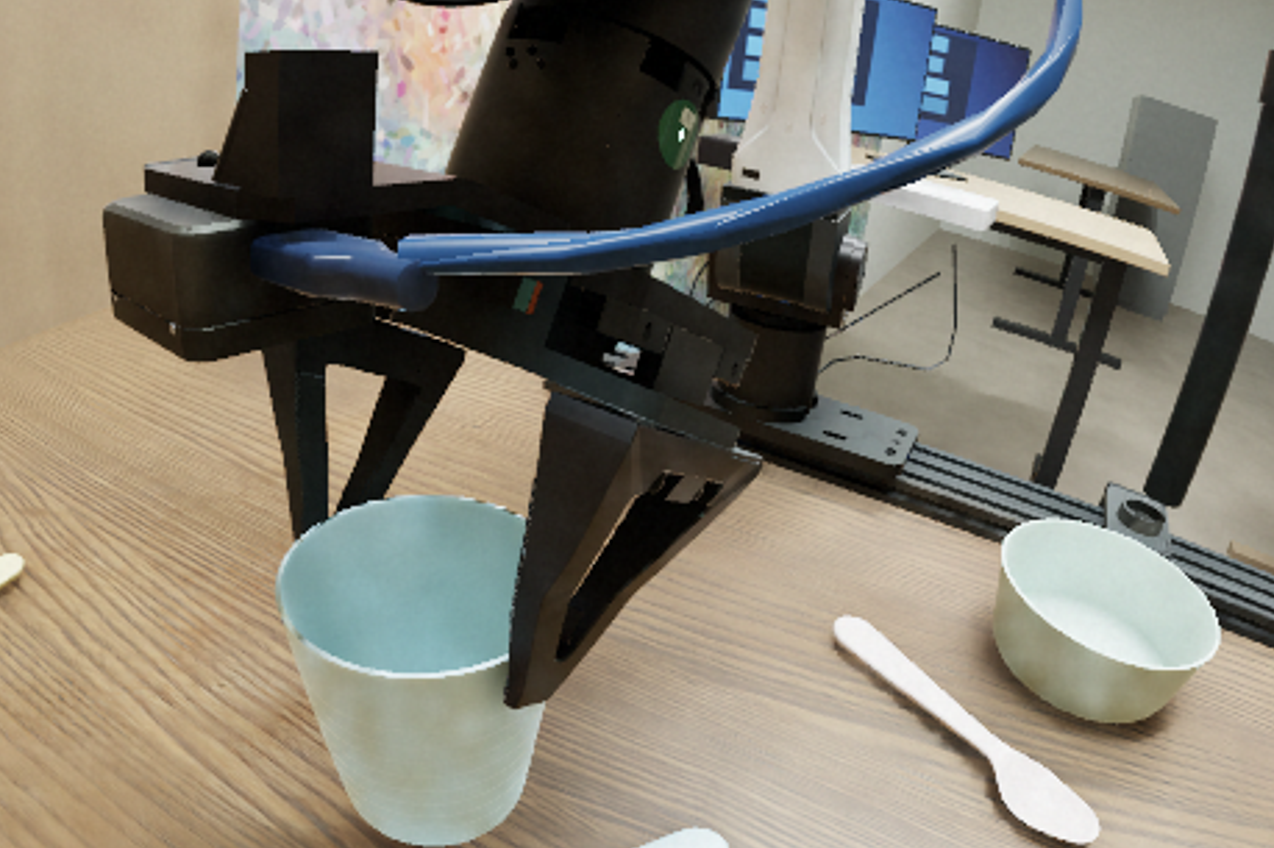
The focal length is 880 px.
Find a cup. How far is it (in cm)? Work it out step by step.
Location: (393, 651)
Edges: (393, 497), (430, 844)
Span in pixels = √((430 - 393)² + (844 - 497)²) = 349 px
Actual span ≈ 10.1 cm
Depth = focal length · actual span / span in pixels = 880 · 10.1 / 349 = 25.5 cm
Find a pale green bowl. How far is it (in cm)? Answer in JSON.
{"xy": [1066, 613], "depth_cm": 41.8}
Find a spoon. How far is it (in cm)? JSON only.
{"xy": [1038, 810], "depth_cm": 30.6}
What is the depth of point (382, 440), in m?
0.250
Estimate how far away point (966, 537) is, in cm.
48.2
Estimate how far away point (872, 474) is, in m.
0.499
